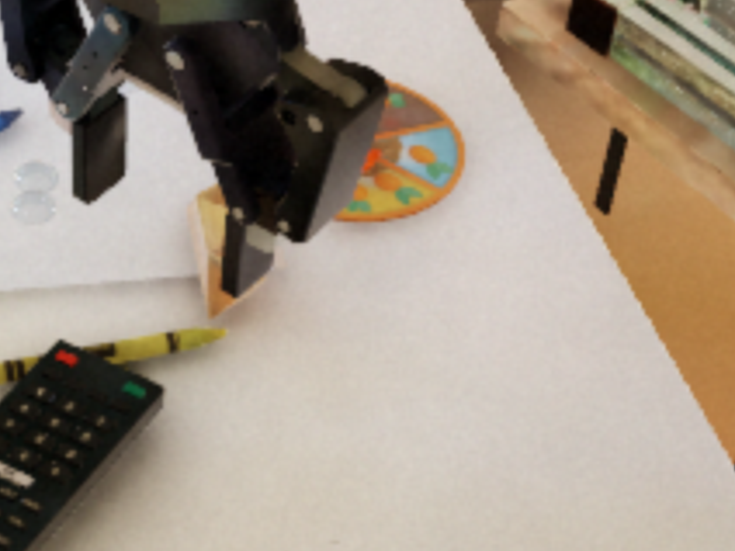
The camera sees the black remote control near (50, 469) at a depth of 25.2 inches.
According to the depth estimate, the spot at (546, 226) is 31.0 inches from the camera.
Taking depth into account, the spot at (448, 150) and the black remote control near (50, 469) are 9.9 inches apart.
